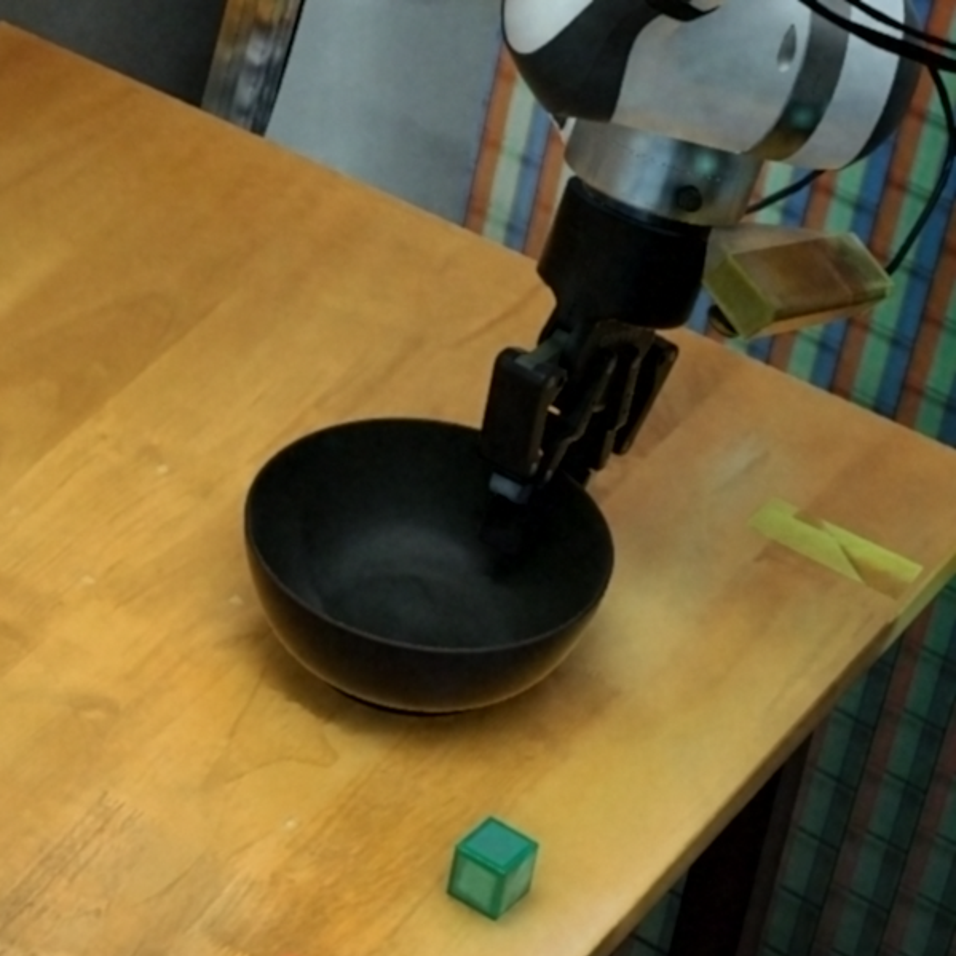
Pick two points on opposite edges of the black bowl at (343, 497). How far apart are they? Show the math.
True size ≈ 17.3 cm
Edge pixels: (250, 486), (577, 640)
Size in the image = sqrt((577 - 250)^2 + (640 - 486)^2) = 361 px
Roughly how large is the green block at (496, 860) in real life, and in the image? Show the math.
True size ≈ 4.0 cm
Edge pixels: (469, 908), (515, 828)
Size in the image = sqrt((515 - 469)^2 + (908 - 828)^2) = 92 px
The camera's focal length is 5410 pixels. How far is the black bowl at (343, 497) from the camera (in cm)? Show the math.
Depth = focal length * true size / size in the image = 5410 * 17.3 / 361 = 259.3 cm
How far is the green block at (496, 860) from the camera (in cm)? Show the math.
Depth = focal length * true size / size in the image = 5410 * 4.0 / 92 = 235.2 cm
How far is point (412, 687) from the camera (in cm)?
242.6
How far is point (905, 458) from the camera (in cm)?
266.4
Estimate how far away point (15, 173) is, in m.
2.77
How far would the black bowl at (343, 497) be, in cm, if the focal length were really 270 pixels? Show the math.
Depth = focal length * true size / size in the image = 270 * 17.3 / 361 = 12.9 cm
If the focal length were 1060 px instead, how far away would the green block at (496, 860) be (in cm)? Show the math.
Depth = focal length * true size / size in the image = 1060 * 4.0 / 92 = 46.1 cm
